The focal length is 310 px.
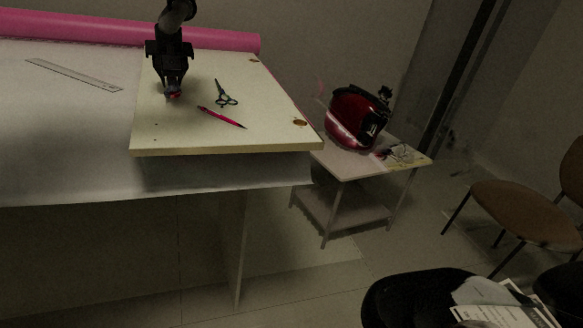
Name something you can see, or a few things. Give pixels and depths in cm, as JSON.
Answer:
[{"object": "pink roll", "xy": [119, 31], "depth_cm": 103.2}, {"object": "iridescent scissors", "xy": [223, 93], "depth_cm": 82.0}, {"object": "pink pen", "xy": [212, 114], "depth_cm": 70.7}, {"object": "clear ruler", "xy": [107, 86], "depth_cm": 79.4}]

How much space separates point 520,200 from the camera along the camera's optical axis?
149.9 centimetres

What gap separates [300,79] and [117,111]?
1150 millimetres

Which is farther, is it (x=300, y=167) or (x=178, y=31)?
(x=300, y=167)

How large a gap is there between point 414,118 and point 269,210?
51.73 inches

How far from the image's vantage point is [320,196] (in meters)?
1.789

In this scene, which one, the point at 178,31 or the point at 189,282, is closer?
the point at 178,31

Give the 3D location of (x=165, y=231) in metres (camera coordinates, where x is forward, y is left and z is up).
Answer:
(1.543, 0.623, -0.335)

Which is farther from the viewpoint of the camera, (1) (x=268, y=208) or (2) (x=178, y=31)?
(1) (x=268, y=208)

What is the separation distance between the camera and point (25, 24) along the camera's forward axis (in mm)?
941

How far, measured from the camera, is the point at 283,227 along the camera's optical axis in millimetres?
1704

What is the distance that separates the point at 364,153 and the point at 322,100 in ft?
1.548

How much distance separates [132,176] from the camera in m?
0.661

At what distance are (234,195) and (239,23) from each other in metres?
0.831

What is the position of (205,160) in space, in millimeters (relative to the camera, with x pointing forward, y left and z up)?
(713, 196, 7)

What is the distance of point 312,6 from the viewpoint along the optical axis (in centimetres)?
151.2

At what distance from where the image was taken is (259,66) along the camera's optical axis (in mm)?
1075

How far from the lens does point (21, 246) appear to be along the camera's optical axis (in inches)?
53.02
